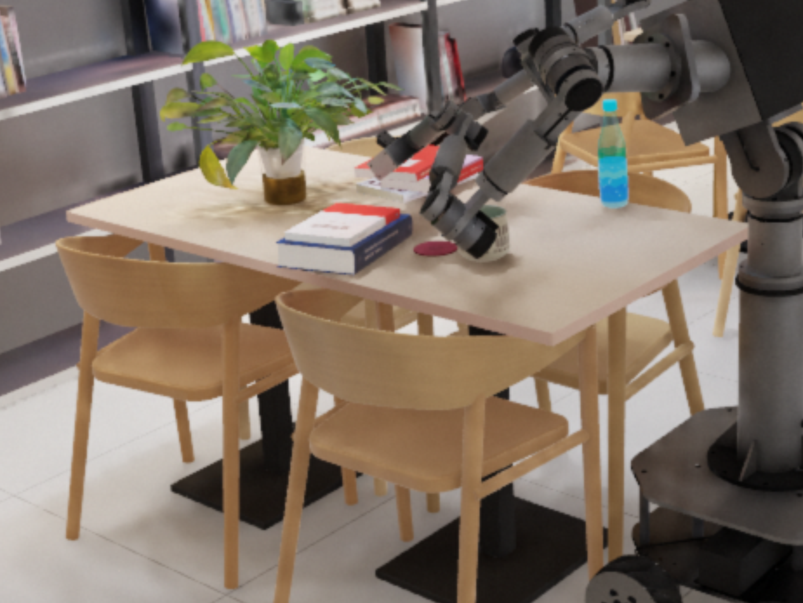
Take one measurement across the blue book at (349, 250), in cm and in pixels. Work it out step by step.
Actual size ≈ 27.5 cm
Edge pixels: (278, 265), (406, 239)
Apparent size = √((406 − 278)² + (265 − 239)²) = 131 px
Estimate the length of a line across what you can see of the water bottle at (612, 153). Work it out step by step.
Actual size ≈ 20.5 cm
Edge pixels: (612, 111), (612, 208)
Apparent size = 208 − 111 = 97 px
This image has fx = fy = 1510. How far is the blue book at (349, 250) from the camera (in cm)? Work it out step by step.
Depth = focal length × actual size / apparent size = 1510 × 27.5 / 131 = 317.0 cm
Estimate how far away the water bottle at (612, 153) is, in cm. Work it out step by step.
Depth = focal length × actual size / apparent size = 1510 × 20.5 / 97 = 319.1 cm
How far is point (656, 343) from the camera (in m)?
3.31
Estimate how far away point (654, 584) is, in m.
2.88
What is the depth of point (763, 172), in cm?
274.2
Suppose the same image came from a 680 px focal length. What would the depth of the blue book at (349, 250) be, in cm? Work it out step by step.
Depth = focal length × actual size / apparent size = 680 × 27.5 / 131 = 142.7 cm
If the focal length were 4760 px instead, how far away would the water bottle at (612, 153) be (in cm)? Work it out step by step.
Depth = focal length × actual size / apparent size = 4760 × 20.5 / 97 = 1006.0 cm
